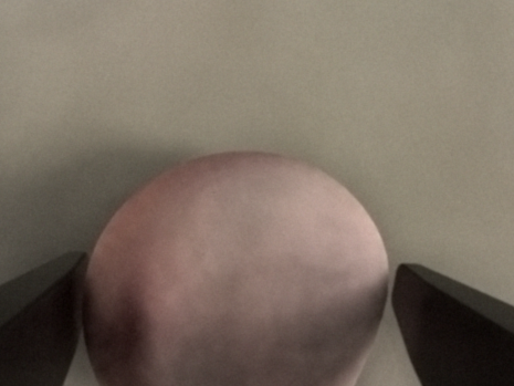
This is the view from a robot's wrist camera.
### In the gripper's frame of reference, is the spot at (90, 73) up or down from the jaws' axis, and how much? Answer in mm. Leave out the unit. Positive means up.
38

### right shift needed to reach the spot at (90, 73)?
no

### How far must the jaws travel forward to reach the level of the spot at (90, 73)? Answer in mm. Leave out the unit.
55

